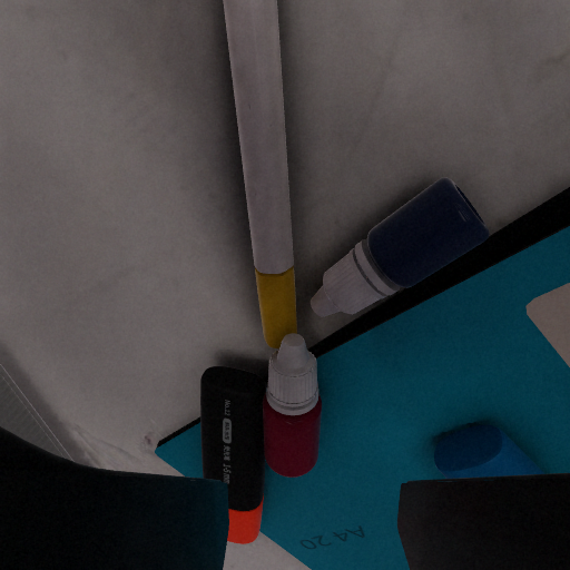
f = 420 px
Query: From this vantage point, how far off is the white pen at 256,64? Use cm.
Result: about 10.2 centimeters
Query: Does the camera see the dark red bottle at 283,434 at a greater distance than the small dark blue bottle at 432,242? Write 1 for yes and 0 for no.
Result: 1
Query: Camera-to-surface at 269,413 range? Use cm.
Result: about 14.5 centimeters
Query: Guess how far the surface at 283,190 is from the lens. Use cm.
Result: about 12.0 centimeters
